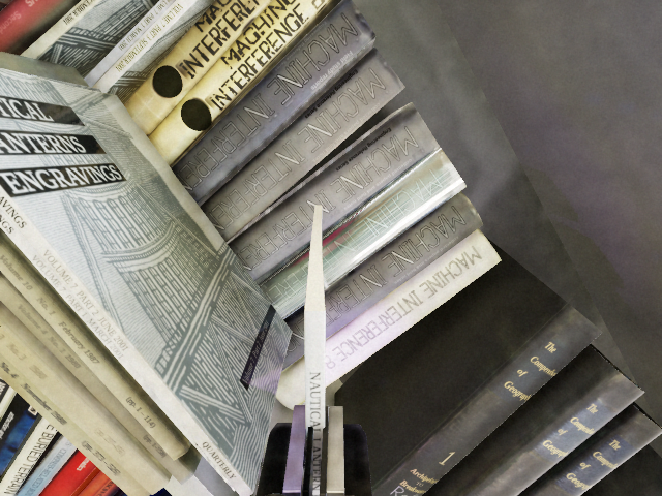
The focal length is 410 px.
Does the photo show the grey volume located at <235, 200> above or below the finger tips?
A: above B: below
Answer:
A: above
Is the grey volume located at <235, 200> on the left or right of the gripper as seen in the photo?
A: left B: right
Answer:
A: left
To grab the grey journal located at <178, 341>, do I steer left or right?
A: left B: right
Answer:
A: left
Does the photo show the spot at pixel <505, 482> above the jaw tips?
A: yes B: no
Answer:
B: no
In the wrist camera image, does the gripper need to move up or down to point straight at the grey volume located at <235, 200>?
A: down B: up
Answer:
B: up
